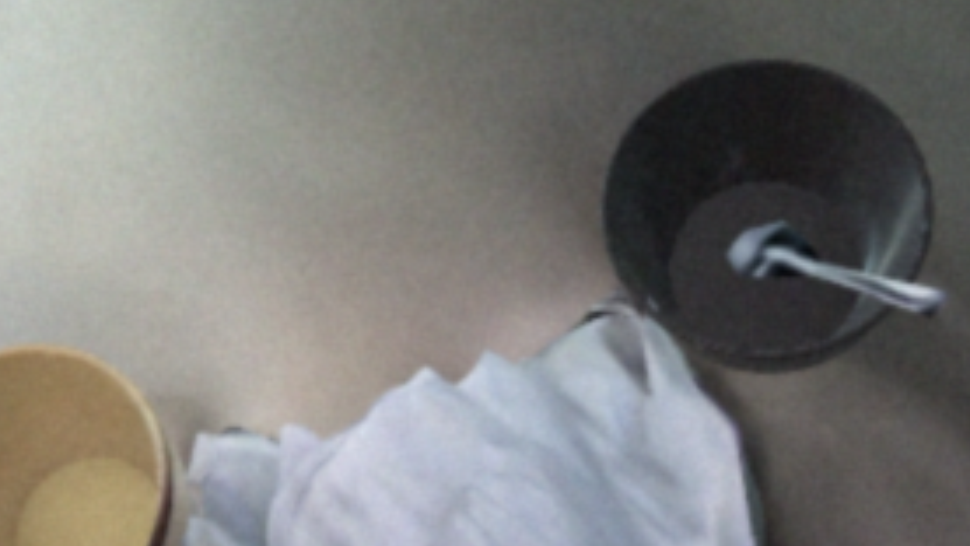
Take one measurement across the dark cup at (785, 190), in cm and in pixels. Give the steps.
Actual span ~ 9.8 cm
Edge pixels: (654, 321), (878, 98)
Span in the image = sqrt((878 - 654)**2 + (321 - 98)**2) = 316 px
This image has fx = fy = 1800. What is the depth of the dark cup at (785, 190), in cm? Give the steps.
Depth = focal length * actual span / span in the image = 1800 * 9.8 / 316 = 55.8 cm
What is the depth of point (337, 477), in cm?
53.8
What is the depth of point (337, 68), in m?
0.682
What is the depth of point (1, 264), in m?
0.687
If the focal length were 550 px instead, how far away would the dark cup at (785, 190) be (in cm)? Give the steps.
Depth = focal length * actual span / span in the image = 550 * 9.8 / 316 = 17.1 cm
